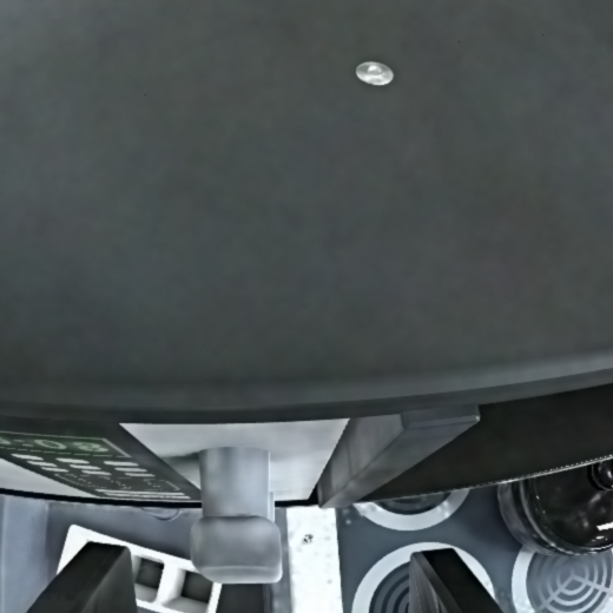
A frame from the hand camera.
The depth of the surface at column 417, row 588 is 0.070 m.
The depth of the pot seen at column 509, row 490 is 0.375 m.
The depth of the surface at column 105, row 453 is 0.104 m.
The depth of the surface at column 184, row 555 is 0.437 m.
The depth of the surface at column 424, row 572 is 0.067 m.
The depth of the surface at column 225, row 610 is 0.417 m.
